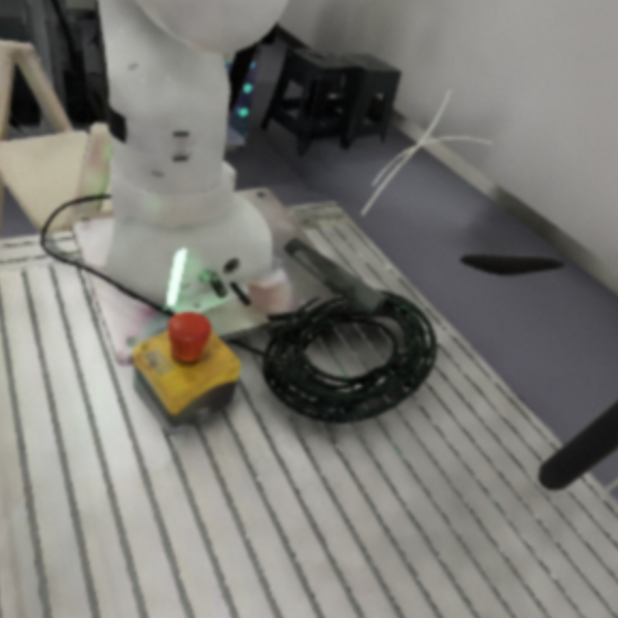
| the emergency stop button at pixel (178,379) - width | 96 millimeters |
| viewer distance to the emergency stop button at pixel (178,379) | 423 millimeters |
